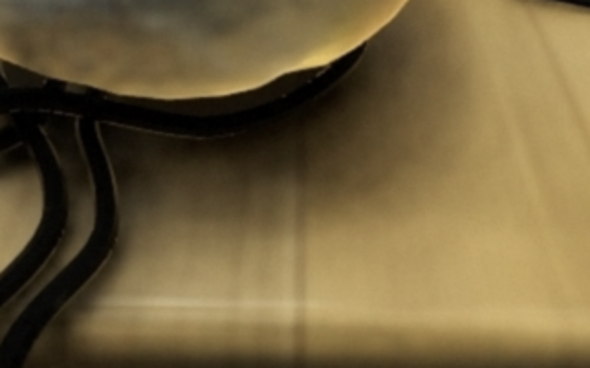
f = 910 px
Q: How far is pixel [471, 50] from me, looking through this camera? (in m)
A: 0.140
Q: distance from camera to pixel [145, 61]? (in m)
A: 0.096
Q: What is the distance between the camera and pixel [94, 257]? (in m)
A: 0.099
